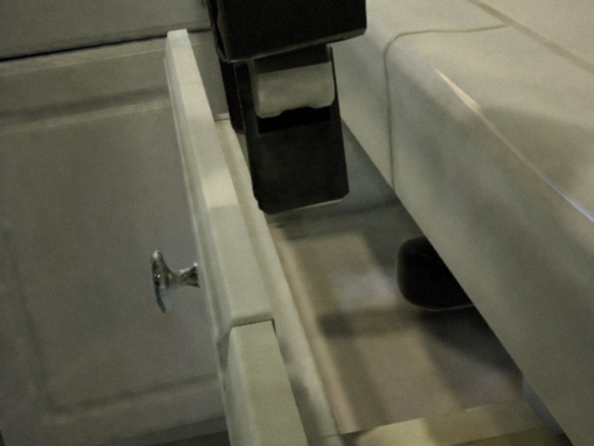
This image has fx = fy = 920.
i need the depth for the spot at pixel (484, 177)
About 8.3 in.
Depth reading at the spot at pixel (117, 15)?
Somewhere near 45.8 in.
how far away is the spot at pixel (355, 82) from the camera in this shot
13.1 in from the camera.
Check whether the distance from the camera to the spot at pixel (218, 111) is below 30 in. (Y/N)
N.
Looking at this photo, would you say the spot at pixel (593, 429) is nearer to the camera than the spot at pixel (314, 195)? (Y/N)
Y.
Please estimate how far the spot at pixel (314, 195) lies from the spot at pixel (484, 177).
~1.5 in
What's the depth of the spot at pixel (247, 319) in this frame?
Roughly 10.0 in.
